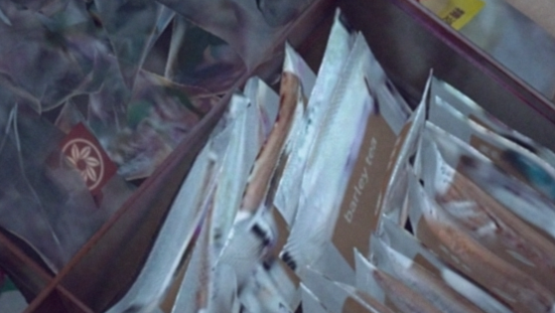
Give me the range from the camera to the point at <493, 86>. Answer in a sentence.
In camera coordinates, the point at <493, 86> has a depth of 48.1 cm.
what is distance of the point at <458, 78> to the camera
Answer in a sentence.
The picture puts the point at <458, 78> at a depth of 49.6 cm.
For this image, determine the depth of the point at <76, 261>. Answer in a sentence.
Seen from the camera, the point at <76, 261> lies at a depth of 46.8 cm.
